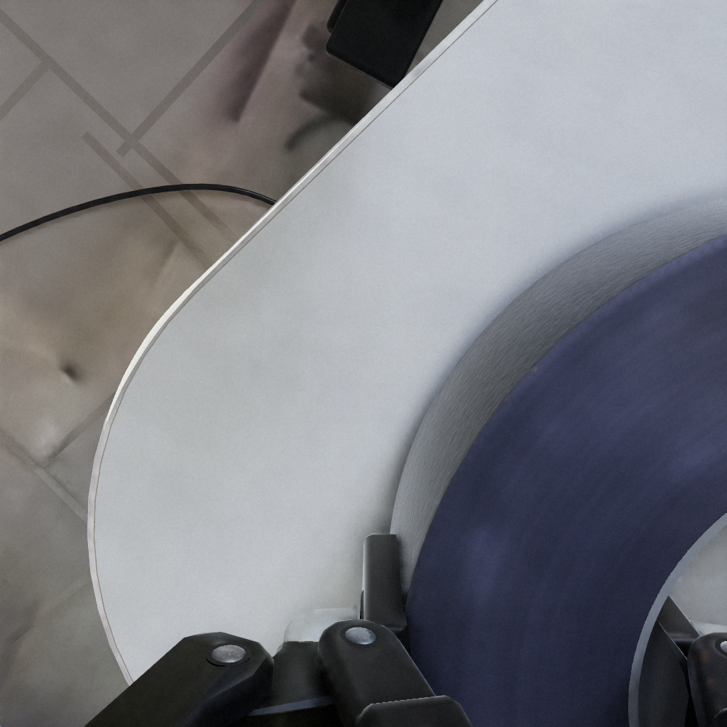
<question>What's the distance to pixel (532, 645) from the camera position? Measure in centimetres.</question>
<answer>13.1</answer>
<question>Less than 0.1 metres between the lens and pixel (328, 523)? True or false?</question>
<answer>false</answer>
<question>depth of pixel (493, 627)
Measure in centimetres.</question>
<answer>13.0</answer>
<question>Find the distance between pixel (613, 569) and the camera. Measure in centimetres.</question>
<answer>12.8</answer>
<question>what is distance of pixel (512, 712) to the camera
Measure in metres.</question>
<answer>0.133</answer>
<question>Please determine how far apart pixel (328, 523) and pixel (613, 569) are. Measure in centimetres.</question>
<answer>6.9</answer>
